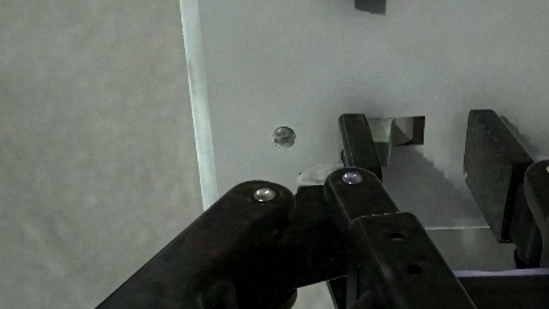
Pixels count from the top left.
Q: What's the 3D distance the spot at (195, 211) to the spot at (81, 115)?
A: about 4.6 cm
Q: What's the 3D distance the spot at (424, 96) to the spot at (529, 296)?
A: about 8.8 cm
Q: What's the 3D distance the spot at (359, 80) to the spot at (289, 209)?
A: about 6.4 cm
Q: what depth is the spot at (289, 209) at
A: about 11.9 cm
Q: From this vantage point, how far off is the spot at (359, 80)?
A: about 17.0 cm
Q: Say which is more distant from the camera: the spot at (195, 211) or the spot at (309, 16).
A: the spot at (195, 211)
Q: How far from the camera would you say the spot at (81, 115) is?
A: about 18.2 cm
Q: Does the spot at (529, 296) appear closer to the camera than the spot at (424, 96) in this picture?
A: yes
